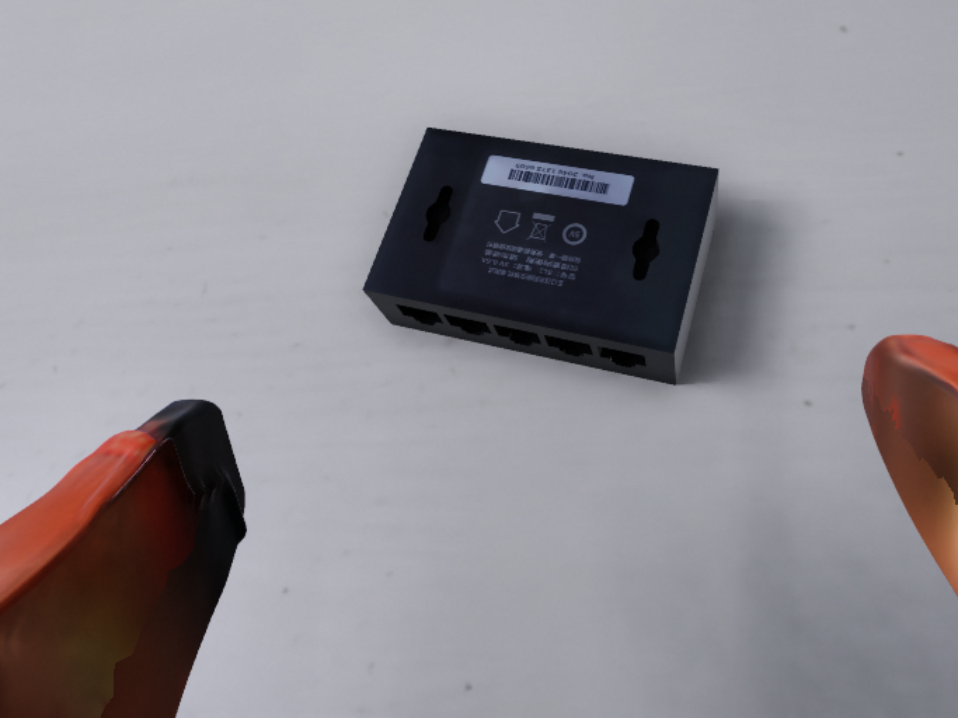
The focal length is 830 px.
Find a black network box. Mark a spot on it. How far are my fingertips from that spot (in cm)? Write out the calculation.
Where the fingertips would meet: pixel (557, 413), depth: about 12.6 cm
Black network box: pixel (466, 211), depth: about 22.0 cm
Ahead = object depth - fingertip depth = 22.0 - 12.6 = 9.4 cm
Right of the fingertips: about -2.2 cm
Down from the fingertips: about -4.2 cm
Total distance = sqrt(ahead^2 + right^2 + down^2) = sqrt(9.4^2 + (-2.2)^2 + (-4.2)^2) = 10.5 cm
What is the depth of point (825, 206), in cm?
22.8
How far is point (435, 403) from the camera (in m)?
0.224
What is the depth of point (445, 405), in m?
0.223
